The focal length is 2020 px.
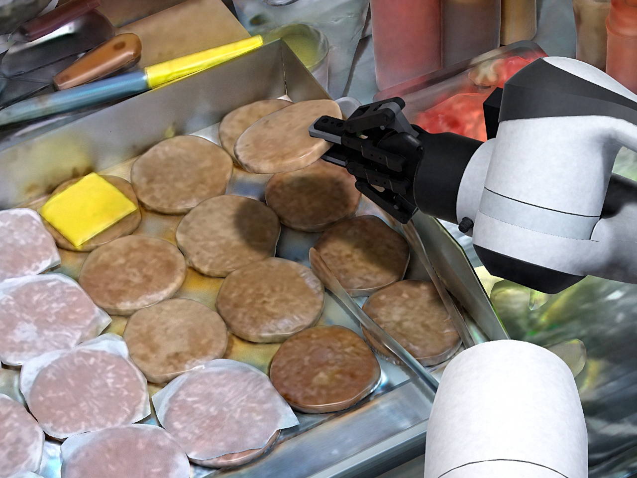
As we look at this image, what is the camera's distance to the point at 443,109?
2224 millimetres

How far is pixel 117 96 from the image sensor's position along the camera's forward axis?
6.869ft

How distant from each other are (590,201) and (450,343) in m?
0.338

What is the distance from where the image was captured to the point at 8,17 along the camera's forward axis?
217.4 centimetres

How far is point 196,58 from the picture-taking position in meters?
2.093

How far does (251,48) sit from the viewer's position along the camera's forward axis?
2.094 meters

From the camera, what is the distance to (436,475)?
4.353 feet

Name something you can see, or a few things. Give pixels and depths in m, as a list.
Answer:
- cooked patty (122, 287): 1.946 m
- paper-covered raw patty (216, 404): 1.843 m

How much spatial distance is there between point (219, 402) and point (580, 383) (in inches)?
15.69

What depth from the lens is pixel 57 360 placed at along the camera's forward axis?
188.9cm

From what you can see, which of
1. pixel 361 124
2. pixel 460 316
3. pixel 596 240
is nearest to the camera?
pixel 596 240

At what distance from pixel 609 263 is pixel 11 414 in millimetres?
583

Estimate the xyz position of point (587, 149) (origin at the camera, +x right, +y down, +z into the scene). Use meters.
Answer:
(0.208, -0.069, 1.559)

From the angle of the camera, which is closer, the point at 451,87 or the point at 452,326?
the point at 452,326

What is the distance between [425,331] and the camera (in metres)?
1.886

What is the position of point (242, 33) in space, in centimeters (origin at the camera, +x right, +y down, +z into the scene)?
(-8.2, -22.1, 217.5)

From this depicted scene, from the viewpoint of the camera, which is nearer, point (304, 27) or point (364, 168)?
point (364, 168)

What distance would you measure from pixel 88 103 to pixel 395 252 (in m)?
0.374
